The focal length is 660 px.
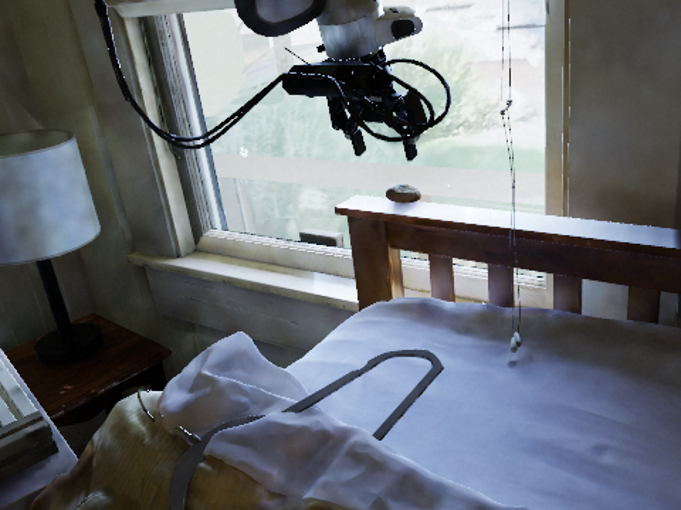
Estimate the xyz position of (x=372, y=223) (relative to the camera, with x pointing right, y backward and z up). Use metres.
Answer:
(0.051, -1.051, 0.051)

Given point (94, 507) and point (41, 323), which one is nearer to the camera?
point (94, 507)

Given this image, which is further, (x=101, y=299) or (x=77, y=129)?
(x=101, y=299)

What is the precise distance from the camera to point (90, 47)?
56.12 inches

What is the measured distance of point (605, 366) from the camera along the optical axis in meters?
0.766

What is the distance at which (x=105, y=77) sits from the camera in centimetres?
143.5

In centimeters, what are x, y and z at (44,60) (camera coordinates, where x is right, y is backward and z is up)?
(-70.1, -157.2, 46.2)

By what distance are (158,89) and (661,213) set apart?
1039 millimetres

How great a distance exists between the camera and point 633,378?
0.740m

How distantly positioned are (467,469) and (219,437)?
0.805 ft

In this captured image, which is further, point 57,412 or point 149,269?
point 149,269

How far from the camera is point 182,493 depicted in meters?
0.577

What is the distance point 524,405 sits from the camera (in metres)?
0.724

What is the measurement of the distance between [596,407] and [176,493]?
442mm

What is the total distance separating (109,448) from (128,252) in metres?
1.080

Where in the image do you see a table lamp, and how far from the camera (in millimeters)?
[33,194], 1313 millimeters

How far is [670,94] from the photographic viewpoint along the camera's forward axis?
82.3 centimetres

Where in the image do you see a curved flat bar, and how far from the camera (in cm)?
(385, 431), 61.2 cm

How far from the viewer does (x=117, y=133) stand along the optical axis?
1.492 metres
